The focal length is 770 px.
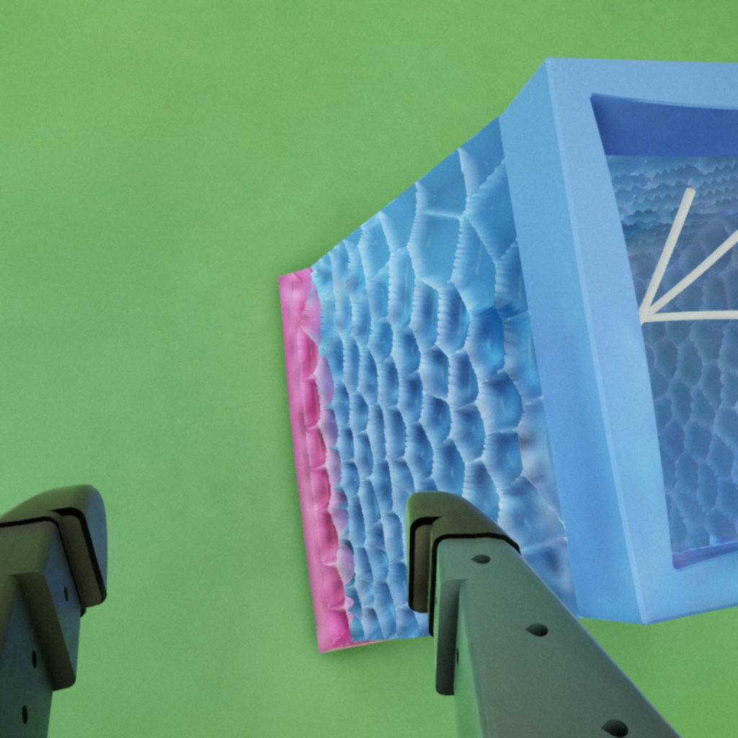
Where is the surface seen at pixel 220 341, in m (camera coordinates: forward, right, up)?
(0.261, -0.050, 0.009)

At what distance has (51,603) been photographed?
0.07 meters

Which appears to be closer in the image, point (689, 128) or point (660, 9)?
point (689, 128)

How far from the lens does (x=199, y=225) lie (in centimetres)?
26.6

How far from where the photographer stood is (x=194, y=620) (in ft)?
0.80

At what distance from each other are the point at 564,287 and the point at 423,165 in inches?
7.09

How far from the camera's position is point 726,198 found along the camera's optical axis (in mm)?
203

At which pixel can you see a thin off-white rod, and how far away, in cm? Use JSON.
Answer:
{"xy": [679, 218], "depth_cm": 18.2}

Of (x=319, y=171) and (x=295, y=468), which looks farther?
(x=319, y=171)

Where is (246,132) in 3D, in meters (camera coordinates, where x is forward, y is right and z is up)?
(0.276, -0.044, 0.085)

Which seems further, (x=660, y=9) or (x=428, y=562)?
(x=660, y=9)

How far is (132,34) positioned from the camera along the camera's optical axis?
0.888ft

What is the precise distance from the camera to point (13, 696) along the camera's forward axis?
0.196 feet

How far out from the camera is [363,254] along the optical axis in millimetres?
206

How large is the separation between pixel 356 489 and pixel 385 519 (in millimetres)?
26

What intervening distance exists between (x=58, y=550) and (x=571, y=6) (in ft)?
1.06

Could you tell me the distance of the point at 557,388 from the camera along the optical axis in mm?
129

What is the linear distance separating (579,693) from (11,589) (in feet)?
0.15
